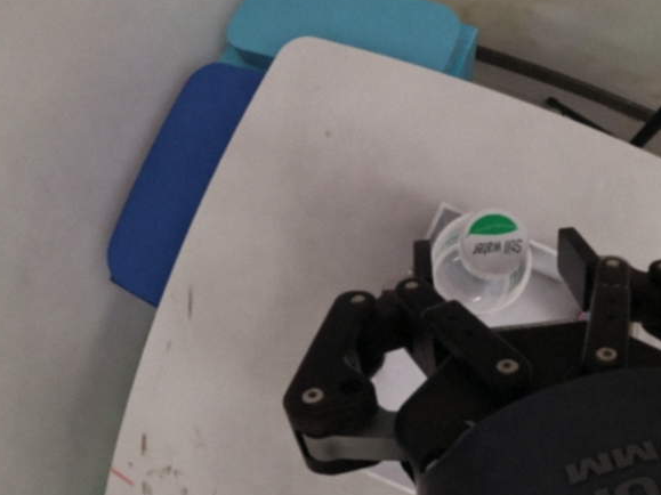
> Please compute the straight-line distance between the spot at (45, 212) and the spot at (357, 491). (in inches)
15.9 in
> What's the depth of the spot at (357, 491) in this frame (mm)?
369 mm
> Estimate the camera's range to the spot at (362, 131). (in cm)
42.5 cm
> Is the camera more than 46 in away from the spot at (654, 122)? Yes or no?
No
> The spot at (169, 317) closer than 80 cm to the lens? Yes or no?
Yes
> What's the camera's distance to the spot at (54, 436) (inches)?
20.5 in
